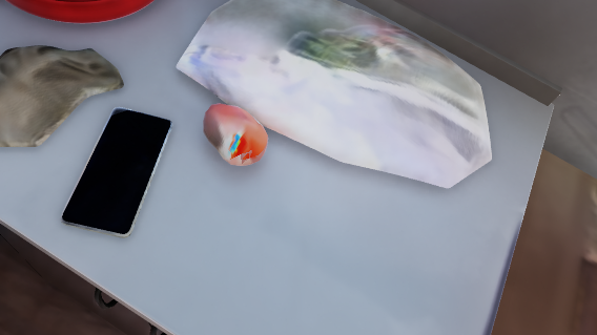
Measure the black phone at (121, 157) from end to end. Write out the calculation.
True size ≈ 15.8 cm
Endpoints: (93, 231), (139, 111)
Apparent size = √((139 − 93)² + (231 − 111)²) = 129 px
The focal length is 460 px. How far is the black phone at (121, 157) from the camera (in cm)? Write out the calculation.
Depth = focal length × true size ÷ apparent size = 460 × 15.8 ÷ 129 = 56.3 cm
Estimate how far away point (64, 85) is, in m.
0.566
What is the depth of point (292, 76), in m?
0.619
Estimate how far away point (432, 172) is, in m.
0.611
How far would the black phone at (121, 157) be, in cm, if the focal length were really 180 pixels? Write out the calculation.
Depth = focal length × true size ÷ apparent size = 180 × 15.8 ÷ 129 = 22.0 cm
